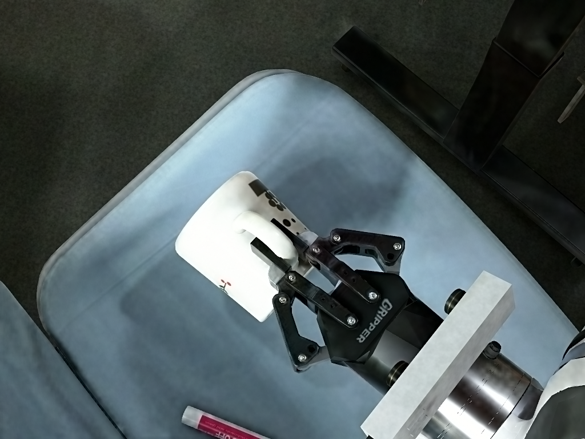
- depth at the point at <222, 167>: 0.812 m
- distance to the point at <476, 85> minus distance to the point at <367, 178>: 0.368 m
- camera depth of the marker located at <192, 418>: 0.758 m
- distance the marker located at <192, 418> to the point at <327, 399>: 0.129 m
